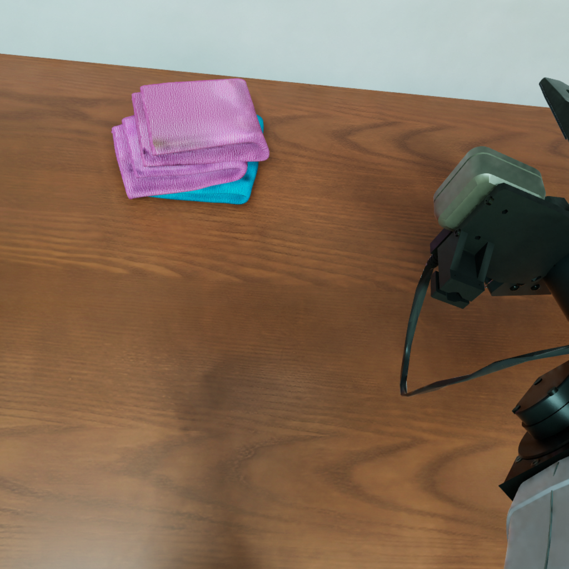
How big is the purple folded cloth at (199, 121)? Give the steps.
Real size ≈ 15.2 cm
Edge pixels: (136, 125), (257, 119)
Apparent size = sqrt((257 - 136)^2 + (125 - 119)^2) = 121 px
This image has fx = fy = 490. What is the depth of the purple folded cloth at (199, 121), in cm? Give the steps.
Distance from the camera = focal length * real size / apparent size = 490 * 15.2 / 121 = 61.6 cm
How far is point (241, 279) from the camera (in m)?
0.602
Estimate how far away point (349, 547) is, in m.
0.486
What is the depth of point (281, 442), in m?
0.523
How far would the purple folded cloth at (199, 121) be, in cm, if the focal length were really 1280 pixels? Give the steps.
Distance from the camera = focal length * real size / apparent size = 1280 * 15.2 / 121 = 160.8 cm
